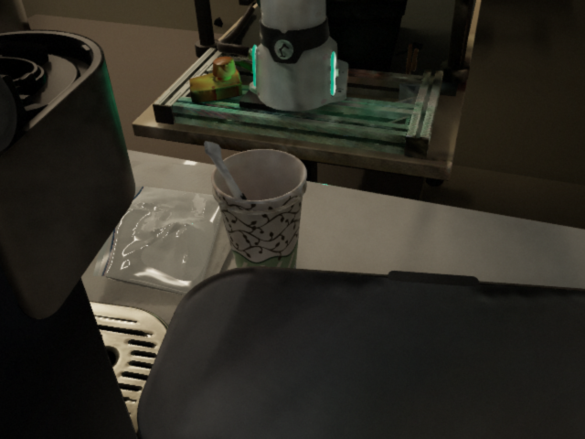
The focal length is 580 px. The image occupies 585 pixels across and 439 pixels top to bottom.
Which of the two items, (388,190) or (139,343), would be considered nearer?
(139,343)

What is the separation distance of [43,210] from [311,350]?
0.470 feet

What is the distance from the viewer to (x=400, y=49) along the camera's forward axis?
1341 millimetres

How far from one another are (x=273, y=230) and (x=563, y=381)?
322 mm

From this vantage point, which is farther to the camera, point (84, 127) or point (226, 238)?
point (226, 238)

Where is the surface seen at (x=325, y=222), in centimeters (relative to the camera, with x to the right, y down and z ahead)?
(3.9, 0.4, 67.1)

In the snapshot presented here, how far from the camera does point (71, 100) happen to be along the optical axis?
290 mm

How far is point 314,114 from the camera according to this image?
103.7 cm

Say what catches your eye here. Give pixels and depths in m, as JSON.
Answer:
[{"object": "white stick", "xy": [236, 191], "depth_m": 0.492}]

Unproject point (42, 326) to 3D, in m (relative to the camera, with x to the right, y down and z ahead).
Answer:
(-0.123, 0.053, 0.286)

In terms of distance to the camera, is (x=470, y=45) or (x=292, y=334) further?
(x=470, y=45)

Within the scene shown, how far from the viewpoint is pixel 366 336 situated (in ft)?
0.842

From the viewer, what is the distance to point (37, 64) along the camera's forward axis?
13.32 inches

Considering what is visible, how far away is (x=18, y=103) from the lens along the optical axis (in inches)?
10.34

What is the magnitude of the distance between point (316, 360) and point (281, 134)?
0.829 metres

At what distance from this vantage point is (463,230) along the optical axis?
2.140 ft

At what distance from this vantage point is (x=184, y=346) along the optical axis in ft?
0.837

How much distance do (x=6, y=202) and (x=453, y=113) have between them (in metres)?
0.976
